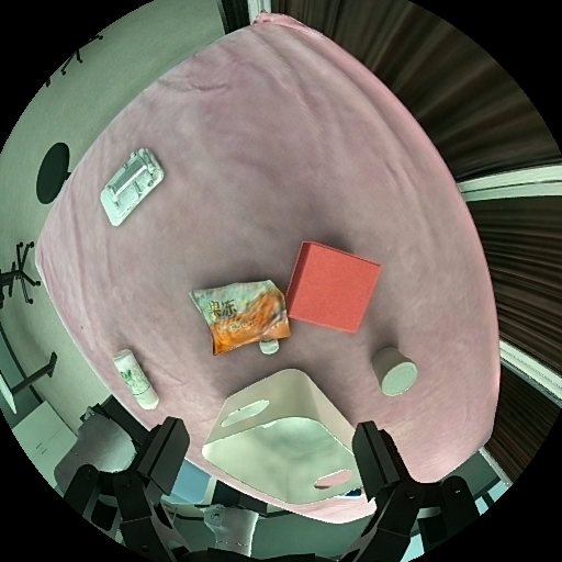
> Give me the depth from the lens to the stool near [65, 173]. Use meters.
0.480m
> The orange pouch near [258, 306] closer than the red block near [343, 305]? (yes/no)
No
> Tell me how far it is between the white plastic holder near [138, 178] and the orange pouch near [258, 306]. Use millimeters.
235mm
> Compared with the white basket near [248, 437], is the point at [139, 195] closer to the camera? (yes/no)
Yes
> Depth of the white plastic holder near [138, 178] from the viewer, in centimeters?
21.7cm
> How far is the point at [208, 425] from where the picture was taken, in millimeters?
304mm
